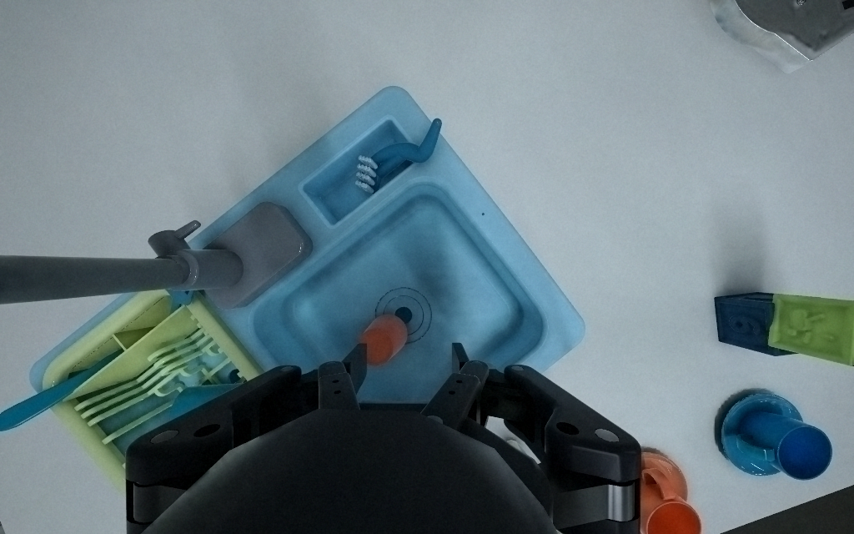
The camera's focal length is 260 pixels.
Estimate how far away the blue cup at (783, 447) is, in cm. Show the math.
Actual span ≈ 5.6 cm
Opposite edges: (774, 466), (797, 419)
Span in the image = √((797 − 774)² + (466 − 419)²) = 52 px
Depth = focal length × actual span / span in the image = 260 × 5.6 / 52 = 28.0 cm
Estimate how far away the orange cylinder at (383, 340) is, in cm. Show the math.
Actual span ≈ 3.3 cm
Opposite edges: (369, 326), (396, 353)
Span in the image = √((396 − 369)² + (353 − 326)²) = 38 px
Depth = focal length × actual span / span in the image = 260 × 3.3 / 38 = 22.6 cm
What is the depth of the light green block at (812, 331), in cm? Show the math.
Actual span ≈ 5.3 cm
Opposite edges: (810, 356), (816, 297)
Span in the image = √((816 − 810)² + (356 − 297)²) = 59 px
Depth = focal length × actual span / span in the image = 260 × 5.3 / 59 = 23.4 cm
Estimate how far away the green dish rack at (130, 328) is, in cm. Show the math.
Actual span ≈ 14.5 cm
Opposite edges: (76, 439), (221, 318)
Span in the image = √((221 − 76)² + (439 − 318)²) = 189 px
Depth = focal length × actual span / span in the image = 260 × 14.5 / 189 = 19.9 cm
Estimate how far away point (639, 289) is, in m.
0.313
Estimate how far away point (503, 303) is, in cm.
27.2
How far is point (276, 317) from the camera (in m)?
0.250
